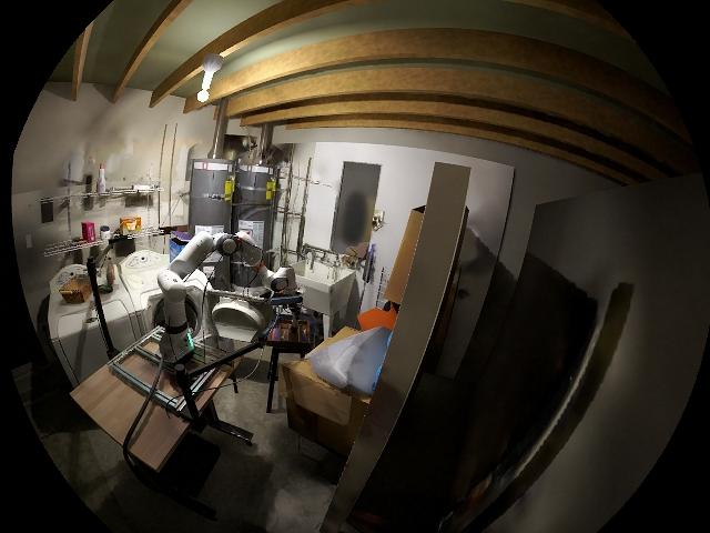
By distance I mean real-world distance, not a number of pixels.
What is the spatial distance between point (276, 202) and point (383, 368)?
2716 millimetres

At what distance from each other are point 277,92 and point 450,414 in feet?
10.469

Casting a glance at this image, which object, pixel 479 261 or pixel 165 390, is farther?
pixel 479 261

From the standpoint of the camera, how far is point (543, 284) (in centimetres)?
114.0

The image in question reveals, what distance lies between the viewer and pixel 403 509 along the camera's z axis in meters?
0.994

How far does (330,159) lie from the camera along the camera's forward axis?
8.096ft

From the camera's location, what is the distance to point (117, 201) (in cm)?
144.2

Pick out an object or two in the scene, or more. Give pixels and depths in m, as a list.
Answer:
- basket (81,284): 1.013 m
- black stool (274,378): 1.573 m

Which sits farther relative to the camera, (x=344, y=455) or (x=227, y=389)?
(x=227, y=389)

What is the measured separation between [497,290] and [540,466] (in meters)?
1.812

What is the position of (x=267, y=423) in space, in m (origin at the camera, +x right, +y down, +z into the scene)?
(-0.662, 1.193, 1.541)

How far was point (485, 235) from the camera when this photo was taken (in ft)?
6.534

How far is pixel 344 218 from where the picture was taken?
2.558 m

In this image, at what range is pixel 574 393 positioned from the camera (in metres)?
0.490

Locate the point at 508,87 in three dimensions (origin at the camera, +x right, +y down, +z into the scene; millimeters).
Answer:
(867, -1011, 947)

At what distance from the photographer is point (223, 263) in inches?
91.29

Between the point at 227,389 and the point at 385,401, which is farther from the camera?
the point at 227,389

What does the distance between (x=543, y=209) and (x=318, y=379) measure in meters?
1.799
